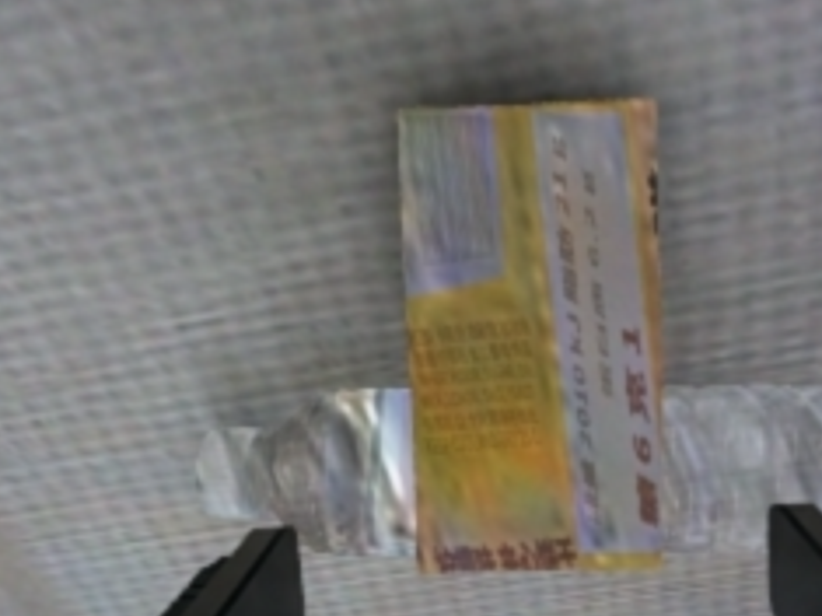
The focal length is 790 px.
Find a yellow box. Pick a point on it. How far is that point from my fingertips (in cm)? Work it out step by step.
Where the fingertips would meet: at (531, 551), depth ≈ 14.9 cm
Yellow box: at (491, 341), depth ≈ 21.9 cm
Ahead = object depth − fingertip depth = 21.9 − 14.9 = 7.0 cm
Right of the fingertips ≈ -0.7 cm
Down from the fingertips ≈ -3.7 cm
Total distance = √(ahead² + right² + down²) = √(7.0² + (-0.7)² + (-3.7)²) = 7.9 cm
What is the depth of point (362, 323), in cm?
27.6
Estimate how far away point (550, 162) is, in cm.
21.5
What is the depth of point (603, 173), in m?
0.21
